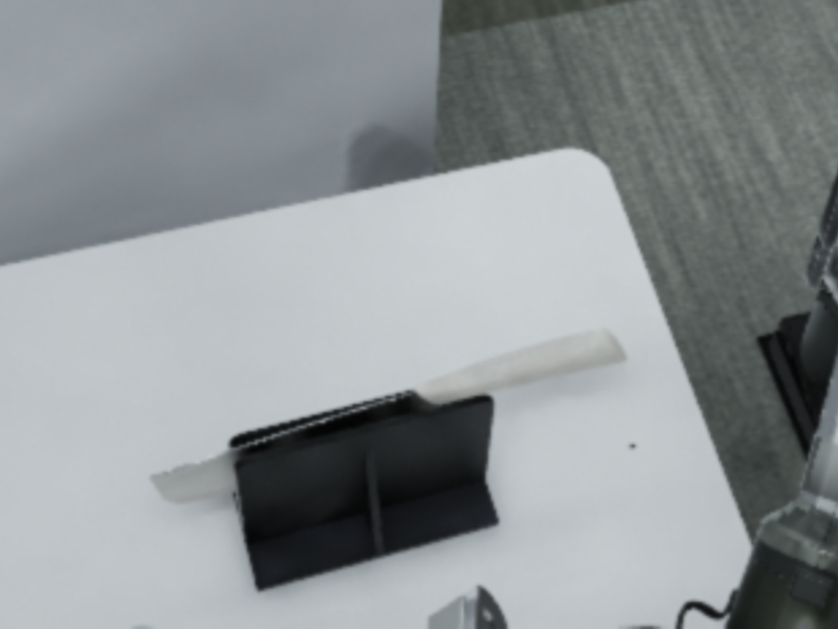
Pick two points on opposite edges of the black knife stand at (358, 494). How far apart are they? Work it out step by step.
Real size ≈ 15.9 cm
Endpoints: (241, 526), (487, 460)
Size in the image = sqrt((487 - 241)^2 + (526 - 460)^2) = 255 px
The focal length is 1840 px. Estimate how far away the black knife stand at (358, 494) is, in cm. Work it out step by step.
Depth = focal length * real size / size in the image = 1840 * 15.9 / 255 = 114.7 cm
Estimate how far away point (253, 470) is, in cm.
107.3
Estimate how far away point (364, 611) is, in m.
1.147
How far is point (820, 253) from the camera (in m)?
1.092
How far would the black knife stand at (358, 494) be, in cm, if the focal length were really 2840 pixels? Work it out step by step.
Depth = focal length * real size / size in the image = 2840 * 15.9 / 255 = 177.1 cm
